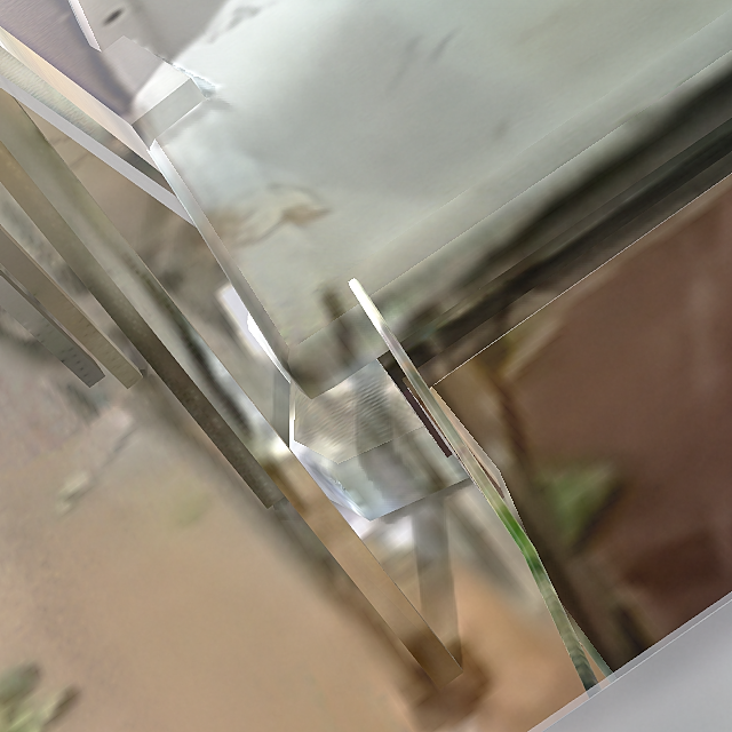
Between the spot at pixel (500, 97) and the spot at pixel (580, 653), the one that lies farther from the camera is the spot at pixel (500, 97).
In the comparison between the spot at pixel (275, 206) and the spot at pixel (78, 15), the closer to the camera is the spot at pixel (275, 206).
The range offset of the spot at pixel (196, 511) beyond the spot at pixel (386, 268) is 149.5cm.
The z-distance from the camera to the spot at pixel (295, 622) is 182.7cm.
